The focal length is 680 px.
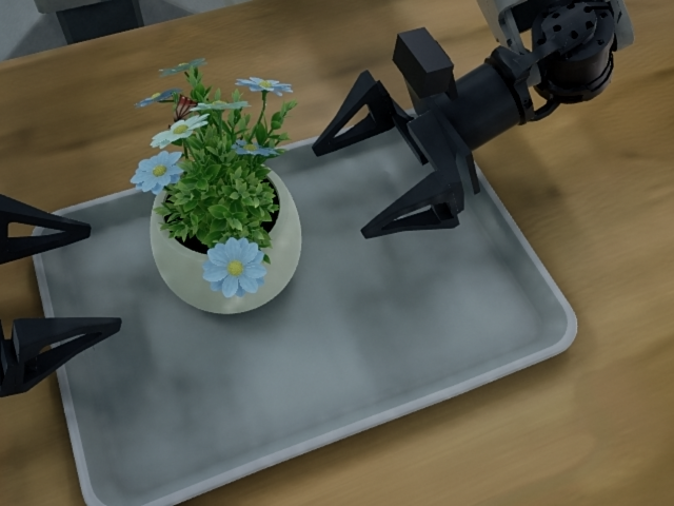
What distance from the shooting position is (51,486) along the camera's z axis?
0.483 m

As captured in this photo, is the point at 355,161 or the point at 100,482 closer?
the point at 100,482

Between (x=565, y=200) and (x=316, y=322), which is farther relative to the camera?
(x=565, y=200)

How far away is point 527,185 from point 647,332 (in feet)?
0.558

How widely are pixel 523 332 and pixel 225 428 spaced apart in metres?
0.249

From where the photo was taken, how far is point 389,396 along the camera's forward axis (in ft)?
1.712

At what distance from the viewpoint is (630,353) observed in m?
0.554

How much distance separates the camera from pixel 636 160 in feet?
2.174

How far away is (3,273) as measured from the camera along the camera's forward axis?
22.49 inches

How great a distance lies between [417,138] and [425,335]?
158 millimetres

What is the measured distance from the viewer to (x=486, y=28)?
756 mm

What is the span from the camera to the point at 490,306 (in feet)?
1.863

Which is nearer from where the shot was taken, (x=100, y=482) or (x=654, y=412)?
(x=100, y=482)

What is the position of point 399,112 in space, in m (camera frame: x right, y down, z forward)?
(0.055, -0.123, 0.597)

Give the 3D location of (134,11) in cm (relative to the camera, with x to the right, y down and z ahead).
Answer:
(-31.4, -37.5, 105.6)

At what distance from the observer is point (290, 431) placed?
50.5 centimetres

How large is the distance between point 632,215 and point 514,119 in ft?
0.565
